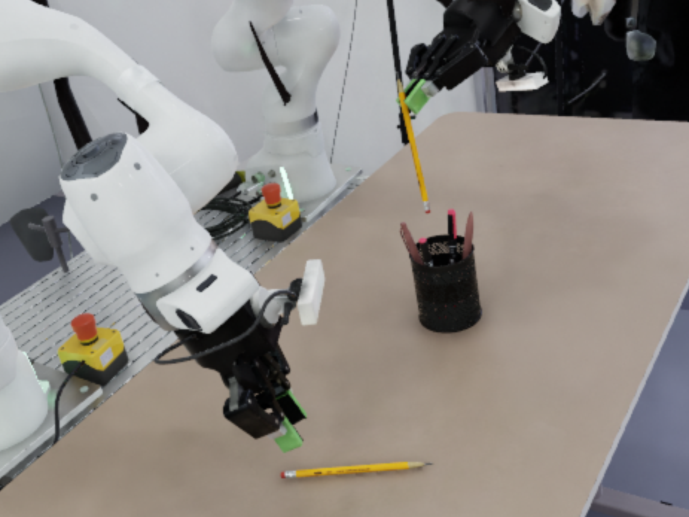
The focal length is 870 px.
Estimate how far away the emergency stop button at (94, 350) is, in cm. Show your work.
Physical size ≈ 9.9 cm
Opposite edges: (68, 338), (124, 365)
Size in the image = √((124 - 68)² + (365 - 338)²) = 62 px
Distance = focal length · physical size / size in the image = 870 · 9.9 / 62 = 138.9 cm
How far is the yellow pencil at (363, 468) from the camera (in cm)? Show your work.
Physical size ≈ 16.0 cm
Opposite edges: (281, 475), (432, 463)
Size in the image = √((432 - 281)² + (475 - 463)²) = 151 px
Distance = focal length · physical size / size in the image = 870 · 16.0 / 151 = 92.2 cm
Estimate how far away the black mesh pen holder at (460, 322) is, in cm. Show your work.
Physical size ≈ 12.6 cm
Opposite edges: (439, 235), (453, 331)
Size in the image = √((453 - 439)² + (331 - 235)²) = 97 px
Distance = focal length · physical size / size in the image = 870 · 12.6 / 97 = 113.0 cm
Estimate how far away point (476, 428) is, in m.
0.944
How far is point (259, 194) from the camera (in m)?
1.801
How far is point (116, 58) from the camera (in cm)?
89.0
